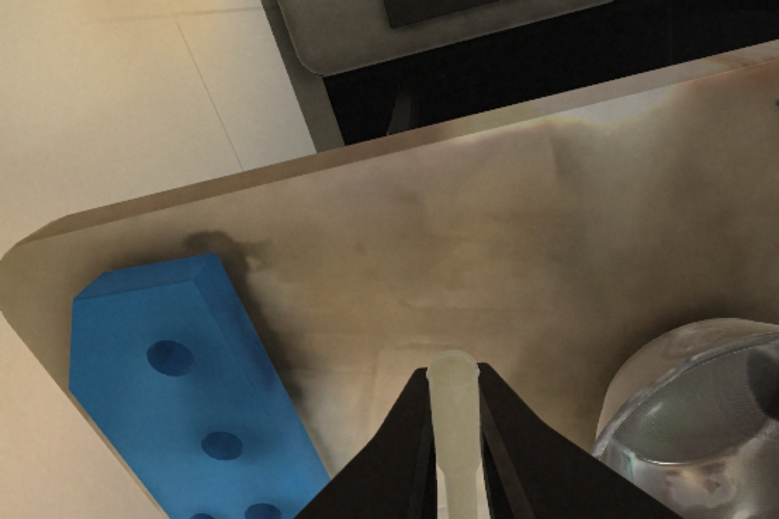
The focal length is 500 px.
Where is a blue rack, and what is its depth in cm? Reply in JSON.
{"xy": [187, 442], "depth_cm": 14.3}
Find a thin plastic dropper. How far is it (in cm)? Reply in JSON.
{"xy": [449, 436], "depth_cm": 10.5}
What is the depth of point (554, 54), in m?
0.872
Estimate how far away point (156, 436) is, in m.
0.142
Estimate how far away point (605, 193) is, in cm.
13.2
